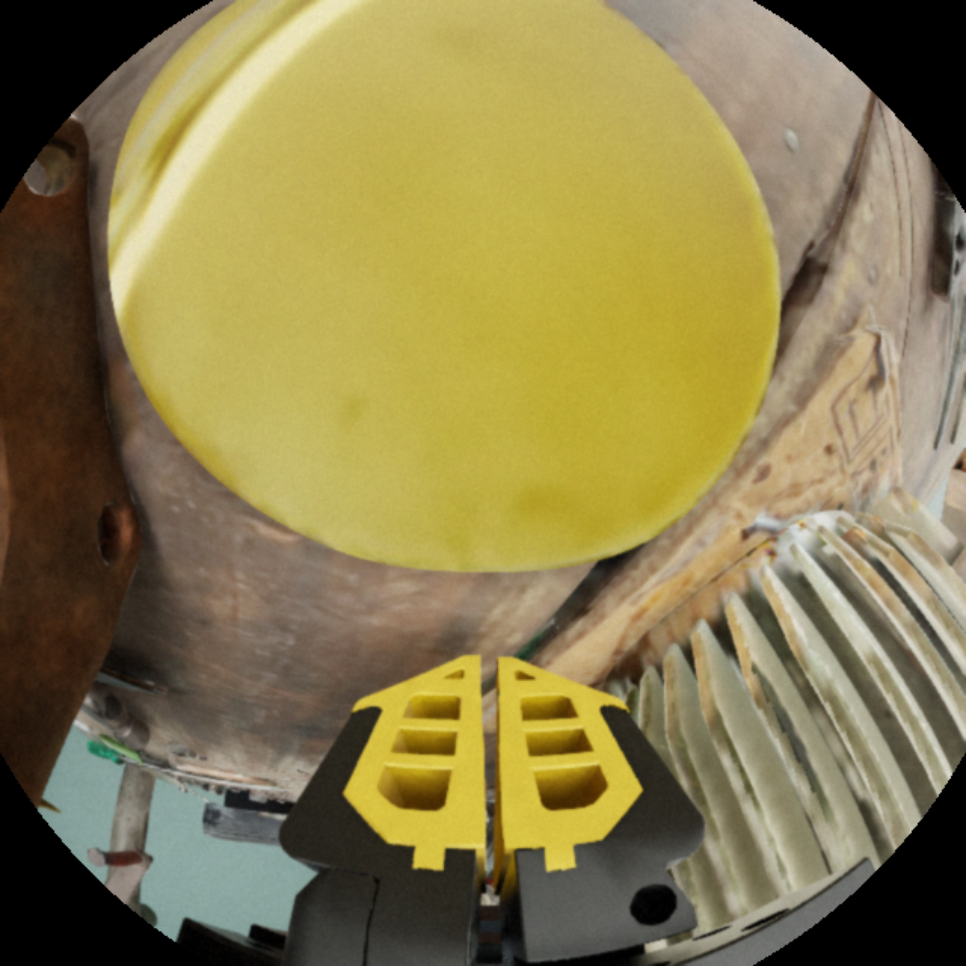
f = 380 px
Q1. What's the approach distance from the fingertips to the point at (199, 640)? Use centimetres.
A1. 2.2 centimetres or so.

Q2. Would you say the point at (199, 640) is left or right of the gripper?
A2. Left, I think.

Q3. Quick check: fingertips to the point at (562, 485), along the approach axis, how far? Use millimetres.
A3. 20 millimetres forward.

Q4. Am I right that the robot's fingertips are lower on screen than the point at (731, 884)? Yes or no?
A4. No.

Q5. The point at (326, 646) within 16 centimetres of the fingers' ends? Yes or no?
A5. Yes

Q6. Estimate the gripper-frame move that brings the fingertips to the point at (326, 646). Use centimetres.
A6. Go 6.3 centimetres left, 2.5 centimetres down and 3.0 centimetres forward.

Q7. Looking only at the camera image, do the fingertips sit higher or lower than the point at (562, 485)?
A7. The fingertips are lower in the camera image.

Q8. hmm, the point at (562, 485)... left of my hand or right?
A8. The answer is right.

